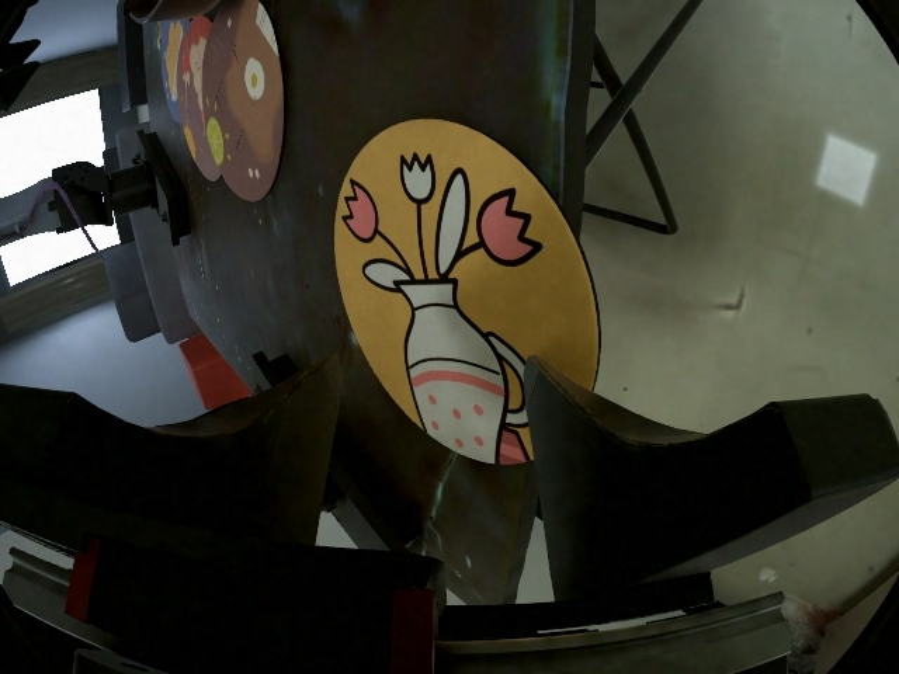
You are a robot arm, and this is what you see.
Estimate how much forward motion is left before the fingertips come level with the yellow round mat at column 394, row 184. [inches] Roughly is fine. Format: JSON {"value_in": 3}
How big is the gap between the gripper tips and the brown round mat at column 260, row 82? [inches] Roughly is fine. Format: JSON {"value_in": 9}
How much further along its pointing direction must the tool tip go to reach the level of the surface at column 360, row 291? [inches] Roughly is fine. Format: JSON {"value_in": 3}
Tell me if the tool tip is pointed at the yellow round mat at column 394, row 184 with no more than 0.4 in of miss. Format: JSON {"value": false}
fingertips to the surface at column 544, row 72 under 8.6 in? Format: JSON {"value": true}
By how much, and which way, is the surface at column 506, row 101 off to the side of the gripper? [inches] Roughly is fine. Format: JSON Use signs: + is right. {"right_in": 1}
What is the projected distance from the fingertips to the surface at column 506, row 101 along the approach direction? [inches] Roughly is fine. Format: JSON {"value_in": 2}
